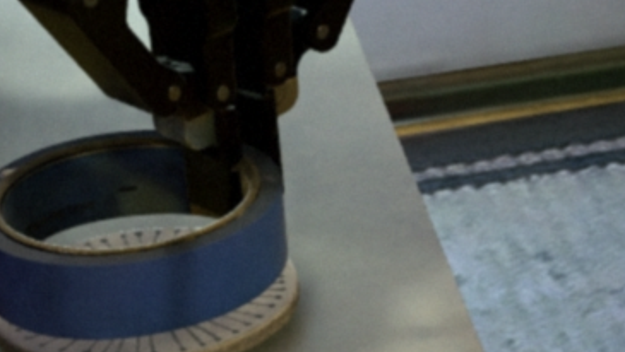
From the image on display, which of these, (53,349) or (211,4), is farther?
(53,349)

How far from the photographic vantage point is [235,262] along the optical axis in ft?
3.358

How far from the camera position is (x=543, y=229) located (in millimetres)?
2963

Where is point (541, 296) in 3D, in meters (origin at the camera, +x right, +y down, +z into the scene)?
(0.187, 0.099, 2.847)

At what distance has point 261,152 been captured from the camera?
107.0cm

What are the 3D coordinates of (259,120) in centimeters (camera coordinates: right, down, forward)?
(-1.6, -1.7, 106.8)

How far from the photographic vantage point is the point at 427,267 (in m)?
1.186

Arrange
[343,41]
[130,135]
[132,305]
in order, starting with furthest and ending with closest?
[343,41] > [130,135] > [132,305]

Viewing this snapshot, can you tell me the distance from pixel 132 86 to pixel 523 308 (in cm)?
182.4

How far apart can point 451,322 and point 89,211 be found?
5.24 inches

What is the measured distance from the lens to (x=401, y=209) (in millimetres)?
1231

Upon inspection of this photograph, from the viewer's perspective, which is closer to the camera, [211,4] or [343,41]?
[211,4]

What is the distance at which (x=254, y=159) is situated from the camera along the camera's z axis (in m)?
1.066

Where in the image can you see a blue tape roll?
[19, 284]

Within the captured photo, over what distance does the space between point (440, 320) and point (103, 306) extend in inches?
6.66

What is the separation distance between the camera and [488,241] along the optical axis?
2952mm

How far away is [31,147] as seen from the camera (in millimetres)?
1313

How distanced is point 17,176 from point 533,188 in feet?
6.540
